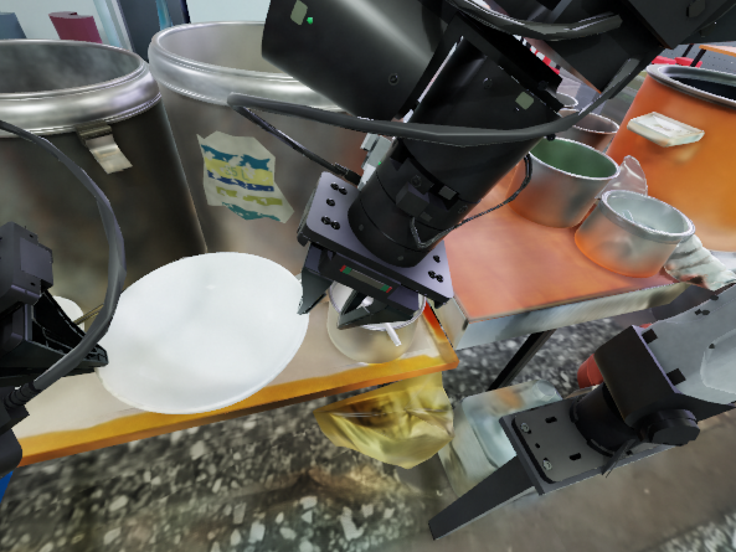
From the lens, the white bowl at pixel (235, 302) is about 353 mm away.
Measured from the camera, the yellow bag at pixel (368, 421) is 573 mm away.
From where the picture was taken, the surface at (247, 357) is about 314 mm away.
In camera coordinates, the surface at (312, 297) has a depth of 222 mm.
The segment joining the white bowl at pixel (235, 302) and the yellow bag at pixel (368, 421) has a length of 345 mm.
